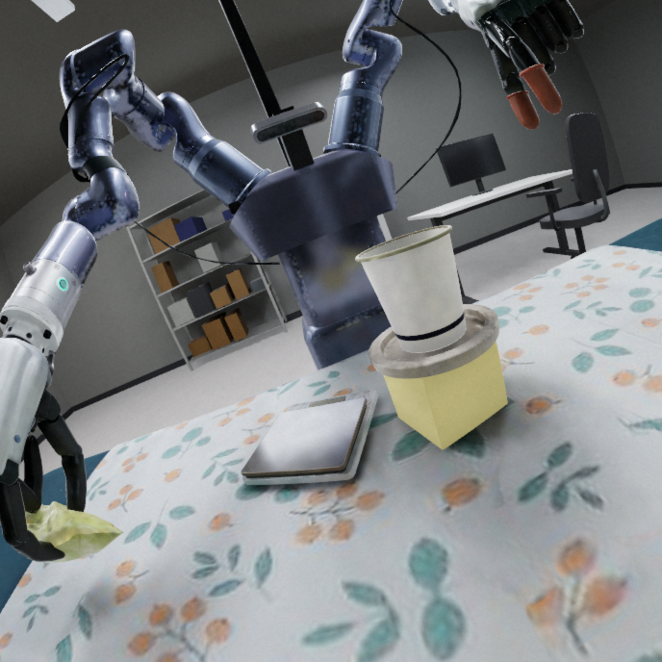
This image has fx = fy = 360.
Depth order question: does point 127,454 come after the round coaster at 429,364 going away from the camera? yes
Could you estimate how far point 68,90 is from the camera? 271 millimeters
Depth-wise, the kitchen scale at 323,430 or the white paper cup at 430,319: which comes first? the white paper cup
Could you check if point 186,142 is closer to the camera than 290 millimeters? no
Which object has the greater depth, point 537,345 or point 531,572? point 537,345
